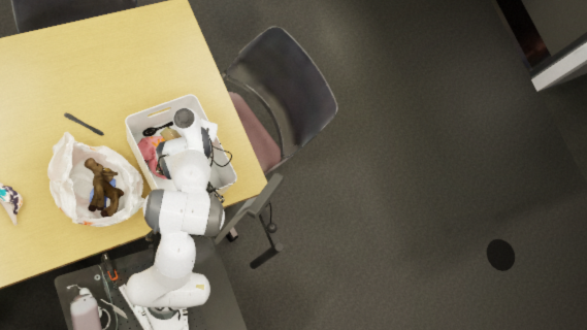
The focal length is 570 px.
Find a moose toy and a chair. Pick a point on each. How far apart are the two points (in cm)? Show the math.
Moose toy: at (99, 191), depth ≈ 203.5 cm
Chair: at (265, 59), depth ≈ 238.1 cm
Difference across the image ≈ 82.8 cm
Depth difference = 238.1 - 203.5 = 34.6 cm
Distance = √(difference across the image² + depth difference²) = √(82.8² + 34.6²) = 89.7 cm
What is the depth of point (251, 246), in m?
3.27
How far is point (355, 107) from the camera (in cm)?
367.0
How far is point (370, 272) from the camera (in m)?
3.41
